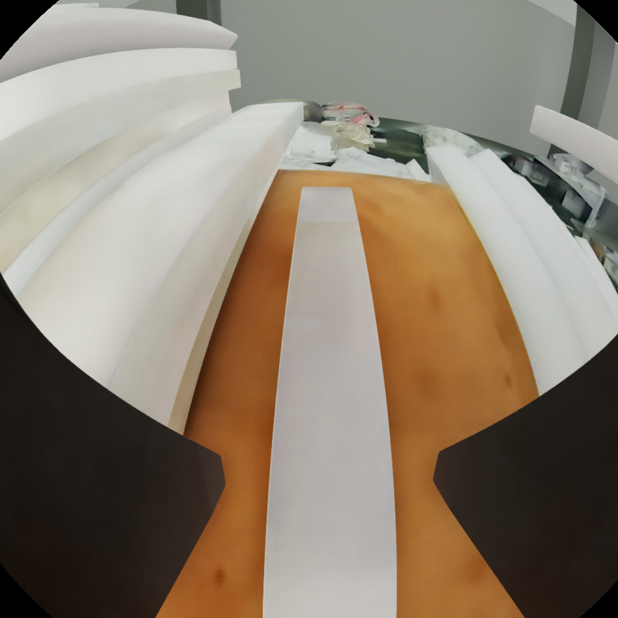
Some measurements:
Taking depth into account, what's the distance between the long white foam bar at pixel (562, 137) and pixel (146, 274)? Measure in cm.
48.0
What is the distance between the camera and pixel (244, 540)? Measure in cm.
7.5
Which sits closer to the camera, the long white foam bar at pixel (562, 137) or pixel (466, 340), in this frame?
pixel (466, 340)
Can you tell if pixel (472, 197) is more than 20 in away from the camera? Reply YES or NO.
NO
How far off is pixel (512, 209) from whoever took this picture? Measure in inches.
9.7
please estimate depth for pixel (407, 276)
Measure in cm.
16.5
